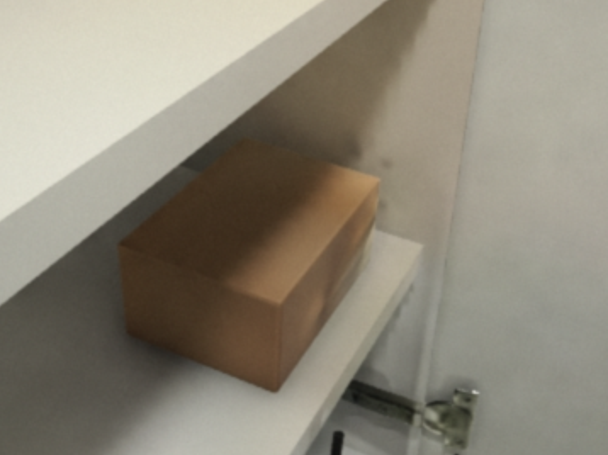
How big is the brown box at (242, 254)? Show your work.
True size ≈ 12.8 cm
Opposite edges: (200, 363), (284, 149)
Apparent size = √((284 − 200)² + (363 − 149)²) = 230 px
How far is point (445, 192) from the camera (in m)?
0.467
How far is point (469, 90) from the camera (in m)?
0.426
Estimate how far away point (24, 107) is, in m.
0.186
